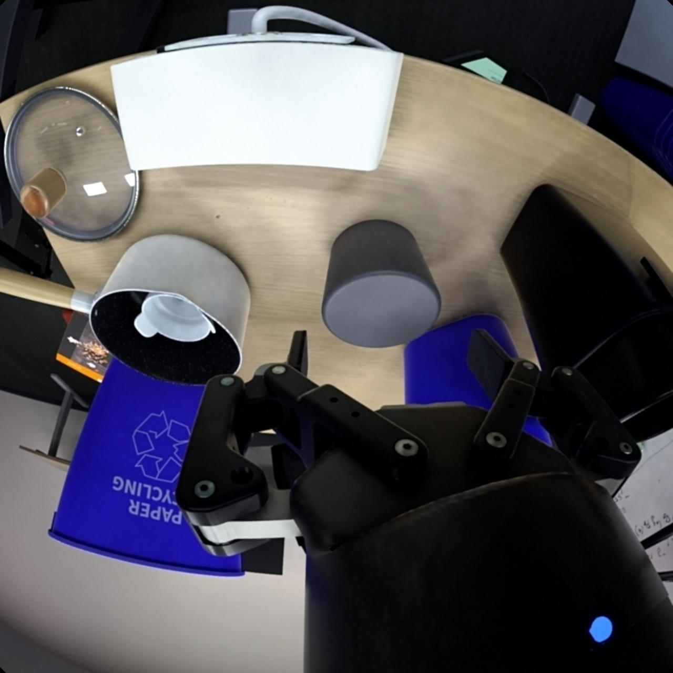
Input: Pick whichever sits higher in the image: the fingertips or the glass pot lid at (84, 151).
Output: The glass pot lid at (84, 151) is higher in the image.
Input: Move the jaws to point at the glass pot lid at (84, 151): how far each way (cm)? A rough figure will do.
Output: Roughly 23 cm to the left and 13 cm up.
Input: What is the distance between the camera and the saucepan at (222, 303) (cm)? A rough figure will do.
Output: The camera is 27 cm from the saucepan at (222, 303).
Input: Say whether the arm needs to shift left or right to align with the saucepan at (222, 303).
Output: The saucepan at (222, 303)? left.
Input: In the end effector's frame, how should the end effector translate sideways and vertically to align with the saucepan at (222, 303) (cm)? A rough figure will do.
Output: The in-plane displacement from the gripper axis to the saucepan at (222, 303) amounts to 13 cm to the left and 2 cm down.
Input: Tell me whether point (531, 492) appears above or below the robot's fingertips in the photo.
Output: Point (531, 492) appears below the robot's fingertips in the photo.
